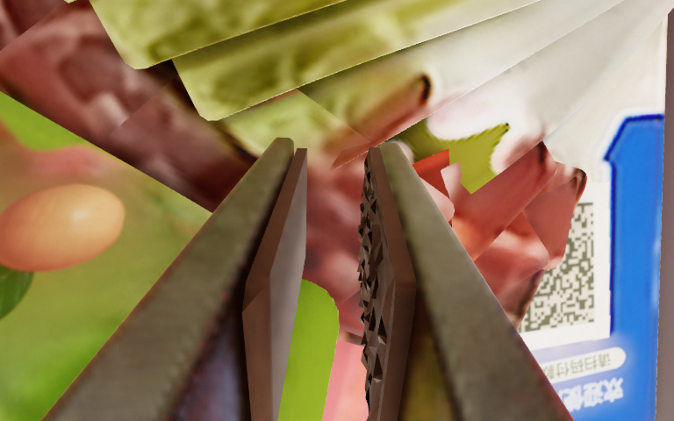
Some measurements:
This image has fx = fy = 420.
Is the distance from the camera to the point at (155, 251) smaller than the distance from the camera to the point at (410, 70)?
yep
The point at (294, 286) or the point at (363, 90): which one is nearer the camera?
the point at (294, 286)
Give me the depth of the point at (542, 215).
approximately 150 mm
Depth reading at the point at (174, 104)?
approximately 97 mm
Work out how far the point at (425, 388) is from the point at (542, 215).
approximately 134 mm
The point at (425, 388) closer than 20 mm to the lens?
nope
Find the real distance, not the image one, between the point at (294, 286) and the point at (363, 90).
approximately 61 mm
distance the point at (155, 251) and the point at (410, 70)
approximately 76 mm
